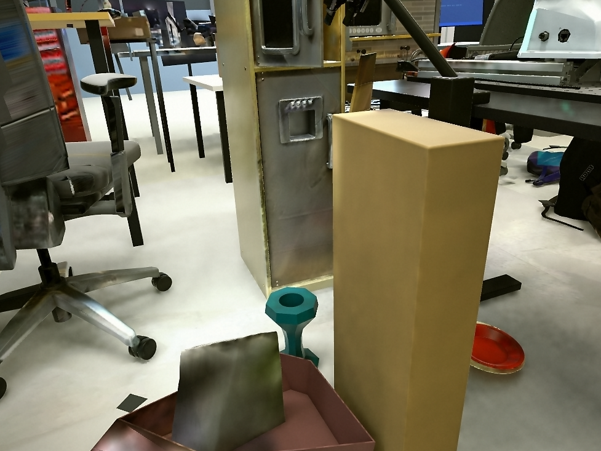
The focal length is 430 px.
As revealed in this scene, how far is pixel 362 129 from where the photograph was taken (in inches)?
27.84

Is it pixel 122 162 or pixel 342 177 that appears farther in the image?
pixel 122 162

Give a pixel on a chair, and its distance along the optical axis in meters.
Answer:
(21, 153), 0.972 meters

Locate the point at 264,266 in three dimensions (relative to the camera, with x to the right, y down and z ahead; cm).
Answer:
(-12.0, 13.4, 142.7)

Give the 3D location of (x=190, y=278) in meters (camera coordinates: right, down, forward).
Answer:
(-0.417, 0.200, 1.638)

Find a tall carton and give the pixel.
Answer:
[416,274]

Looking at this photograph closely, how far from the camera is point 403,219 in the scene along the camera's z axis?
63.5cm

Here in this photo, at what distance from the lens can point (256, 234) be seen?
4.767 feet

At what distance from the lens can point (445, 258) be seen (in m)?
0.63

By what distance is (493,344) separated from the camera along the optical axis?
3.925 ft

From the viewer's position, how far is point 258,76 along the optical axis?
1180 mm

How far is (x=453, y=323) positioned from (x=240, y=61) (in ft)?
3.04

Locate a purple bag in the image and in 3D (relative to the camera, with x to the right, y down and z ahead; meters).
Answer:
(549,168), at (1.469, -0.335, 2.565)

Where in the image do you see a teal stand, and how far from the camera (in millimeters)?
(304, 304), 1073 millimeters

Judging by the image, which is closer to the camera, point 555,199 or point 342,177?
point 342,177

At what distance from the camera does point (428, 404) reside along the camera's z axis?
742mm

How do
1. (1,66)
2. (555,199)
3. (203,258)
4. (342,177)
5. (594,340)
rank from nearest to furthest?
(342,177) → (1,66) → (594,340) → (203,258) → (555,199)

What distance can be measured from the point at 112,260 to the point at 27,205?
81.5 cm

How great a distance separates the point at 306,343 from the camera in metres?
1.26

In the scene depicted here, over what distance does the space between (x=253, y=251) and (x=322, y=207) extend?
1.028ft

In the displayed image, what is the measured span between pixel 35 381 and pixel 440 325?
1.08 m
